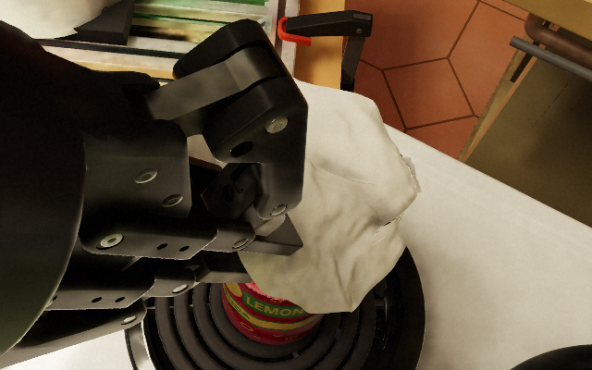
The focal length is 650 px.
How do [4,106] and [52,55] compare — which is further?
[52,55]

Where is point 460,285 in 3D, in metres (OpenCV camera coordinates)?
(0.109, 0.067, 0.429)

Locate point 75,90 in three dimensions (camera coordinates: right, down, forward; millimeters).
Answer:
(-42, -18, 122)

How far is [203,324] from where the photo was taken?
1.291 ft

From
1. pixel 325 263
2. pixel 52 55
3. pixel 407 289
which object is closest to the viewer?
pixel 52 55

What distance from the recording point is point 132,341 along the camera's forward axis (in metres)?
0.40

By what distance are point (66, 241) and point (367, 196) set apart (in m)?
0.18

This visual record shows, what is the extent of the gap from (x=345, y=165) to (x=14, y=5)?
1.533 ft

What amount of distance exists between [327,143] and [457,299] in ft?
0.62

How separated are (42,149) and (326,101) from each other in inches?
7.96

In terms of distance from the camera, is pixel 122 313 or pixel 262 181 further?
pixel 122 313

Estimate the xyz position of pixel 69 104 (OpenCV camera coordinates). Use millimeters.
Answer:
(-41, -15, 118)

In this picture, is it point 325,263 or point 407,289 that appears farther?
point 407,289

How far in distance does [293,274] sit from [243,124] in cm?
12.0

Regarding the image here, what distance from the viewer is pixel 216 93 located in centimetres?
14.2

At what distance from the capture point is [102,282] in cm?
16.6

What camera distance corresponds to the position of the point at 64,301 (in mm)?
160

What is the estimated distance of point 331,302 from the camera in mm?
263

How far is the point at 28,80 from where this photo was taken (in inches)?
4.36

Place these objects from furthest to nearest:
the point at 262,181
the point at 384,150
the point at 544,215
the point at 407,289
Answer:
the point at 544,215 → the point at 407,289 → the point at 384,150 → the point at 262,181

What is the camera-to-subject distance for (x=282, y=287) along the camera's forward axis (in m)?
0.24

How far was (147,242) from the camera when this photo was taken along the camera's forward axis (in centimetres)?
15.6

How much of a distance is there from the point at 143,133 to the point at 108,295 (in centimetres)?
6.0
